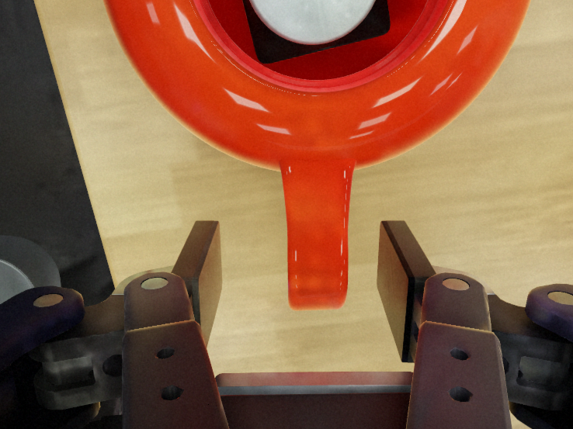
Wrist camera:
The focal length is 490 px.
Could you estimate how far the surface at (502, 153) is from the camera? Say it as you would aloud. one hundred ninety-three millimetres
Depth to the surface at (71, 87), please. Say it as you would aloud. one hundred eighty-five millimetres
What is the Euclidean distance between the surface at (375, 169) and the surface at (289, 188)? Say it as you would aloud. eighty-nine millimetres
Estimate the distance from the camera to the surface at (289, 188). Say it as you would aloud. one hundred fifteen millimetres
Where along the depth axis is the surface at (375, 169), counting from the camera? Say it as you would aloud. one hundred ninety-six millimetres
